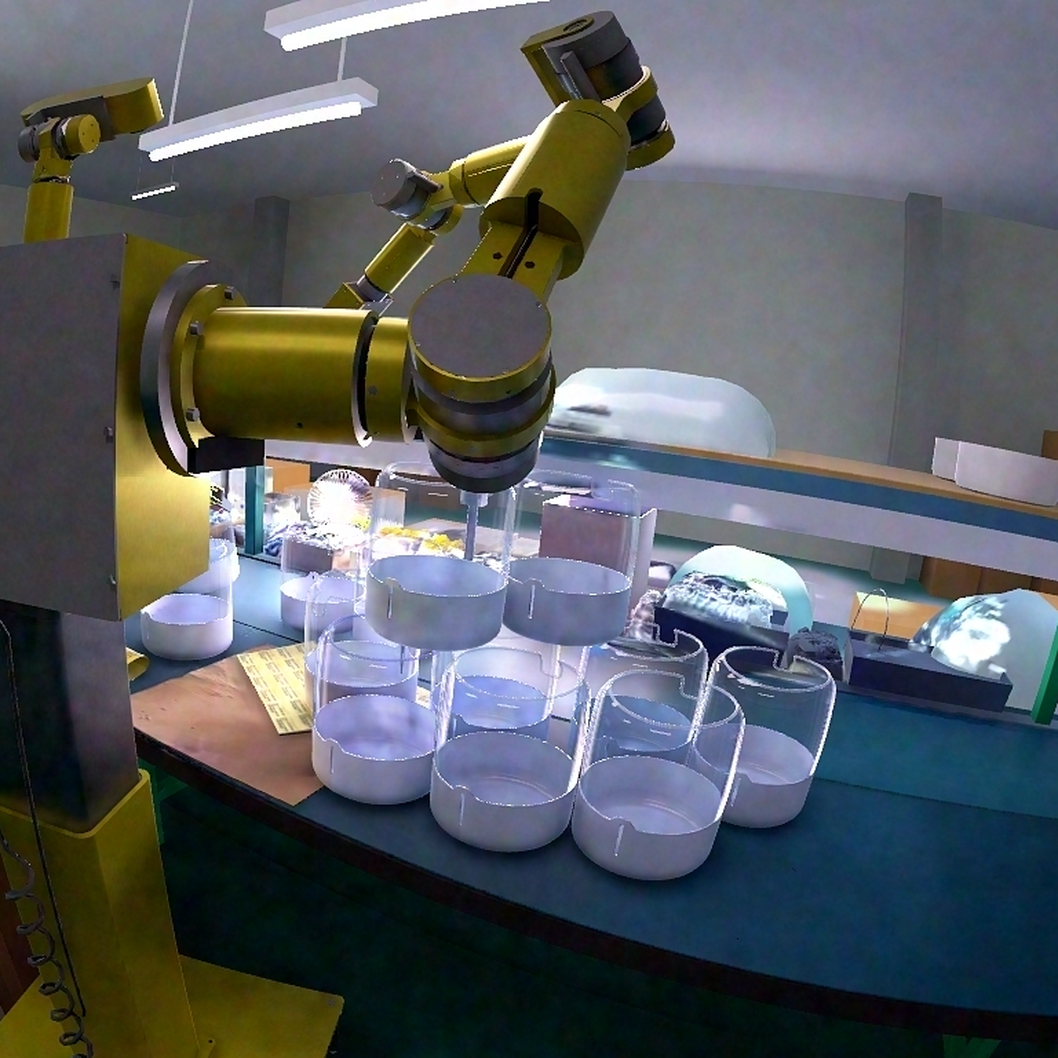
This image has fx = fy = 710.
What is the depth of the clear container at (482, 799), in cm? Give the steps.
Physical span ≈ 16.7 cm
Edge pixels: (434, 740), (581, 759)
Span in pixels = √((581 − 434)² + (759 − 740)²) = 148 px
Distance = focal length × physical span / span in pixels = 710 × 16.7 / 148 = 80.1 cm
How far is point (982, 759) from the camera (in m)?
0.92
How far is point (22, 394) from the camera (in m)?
0.47
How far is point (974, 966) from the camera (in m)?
0.49
